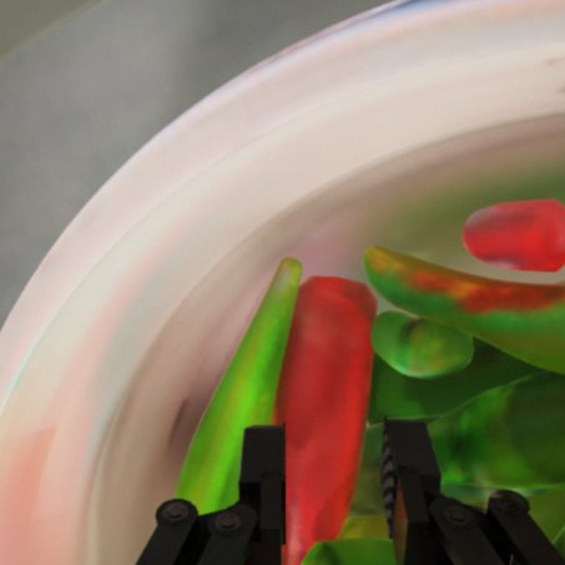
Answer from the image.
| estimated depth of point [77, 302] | 15.2 centimetres |
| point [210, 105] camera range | 13.0 centimetres |
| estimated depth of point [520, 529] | 14.1 centimetres |
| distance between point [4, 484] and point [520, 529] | 10.6 centimetres |
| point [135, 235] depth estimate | 14.3 centimetres |
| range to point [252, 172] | 14.0 centimetres |
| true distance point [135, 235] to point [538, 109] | 7.2 centimetres |
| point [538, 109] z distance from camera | 13.2 centimetres |
